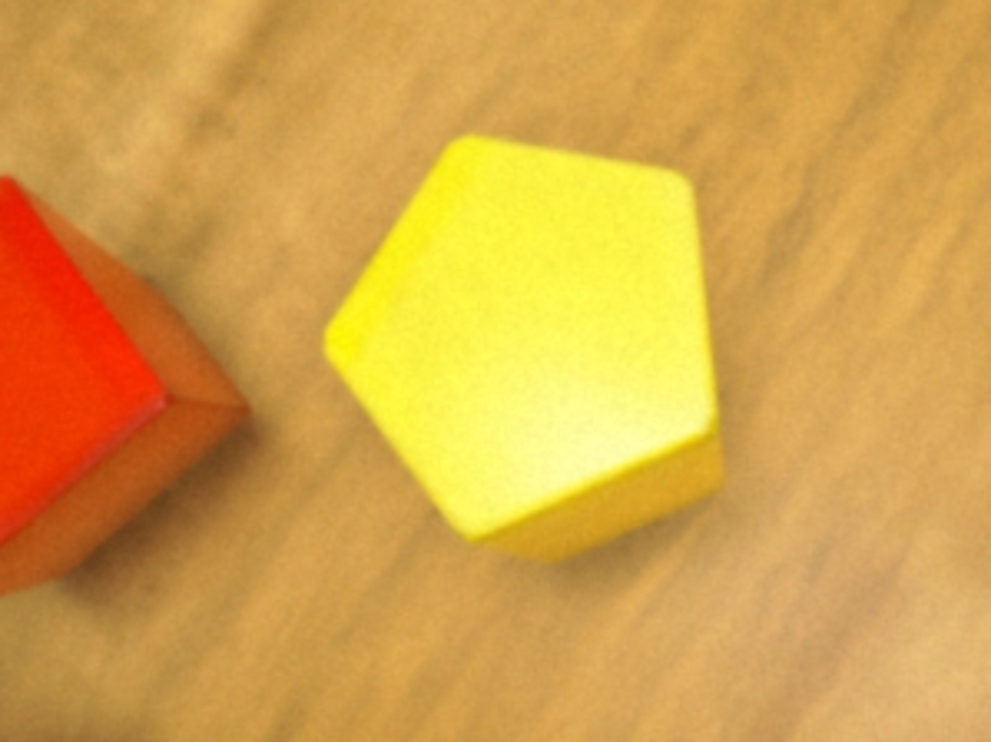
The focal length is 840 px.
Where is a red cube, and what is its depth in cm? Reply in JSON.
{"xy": [97, 395], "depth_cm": 9.8}
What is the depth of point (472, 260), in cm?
8.2
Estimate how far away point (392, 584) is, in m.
0.121
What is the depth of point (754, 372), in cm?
11.7
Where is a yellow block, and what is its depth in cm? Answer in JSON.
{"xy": [548, 299], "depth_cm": 8.0}
